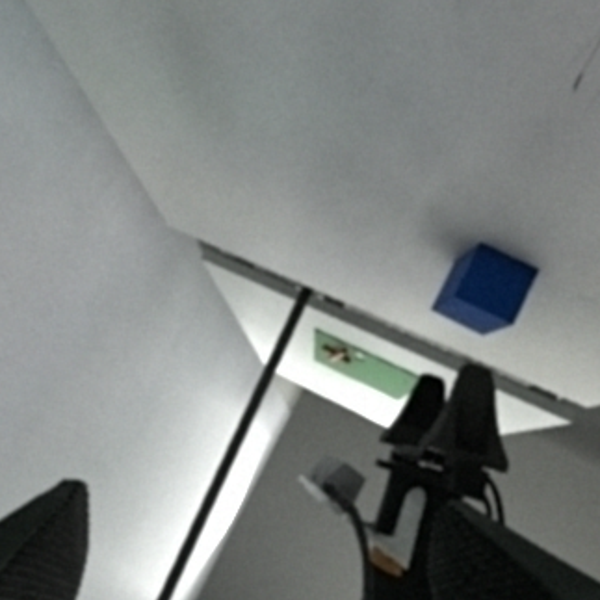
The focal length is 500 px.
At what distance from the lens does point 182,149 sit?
501mm

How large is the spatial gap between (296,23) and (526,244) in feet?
0.733

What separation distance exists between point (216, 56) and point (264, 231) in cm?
26.3

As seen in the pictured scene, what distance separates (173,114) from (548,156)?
294 mm

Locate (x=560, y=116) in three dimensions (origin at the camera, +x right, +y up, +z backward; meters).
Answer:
(0.124, 0.089, -0.286)

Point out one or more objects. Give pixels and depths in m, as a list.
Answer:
- blue cube (496, 286): 0.414 m

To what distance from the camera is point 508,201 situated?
0.364m

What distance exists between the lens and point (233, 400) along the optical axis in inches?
69.12

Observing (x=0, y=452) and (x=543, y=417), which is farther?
(x=543, y=417)

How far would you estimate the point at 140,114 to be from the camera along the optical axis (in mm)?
473

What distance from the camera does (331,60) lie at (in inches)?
12.37

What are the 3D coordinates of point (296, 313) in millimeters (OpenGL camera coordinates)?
(-14, -24, -778)

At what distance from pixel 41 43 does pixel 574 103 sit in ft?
1.289

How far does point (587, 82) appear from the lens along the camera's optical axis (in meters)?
0.263

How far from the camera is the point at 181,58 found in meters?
0.371

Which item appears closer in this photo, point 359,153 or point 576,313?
point 359,153

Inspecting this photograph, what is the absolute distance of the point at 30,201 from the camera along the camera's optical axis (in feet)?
1.525

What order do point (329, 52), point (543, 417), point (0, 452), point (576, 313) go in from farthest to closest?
point (543, 417) → point (0, 452) → point (576, 313) → point (329, 52)
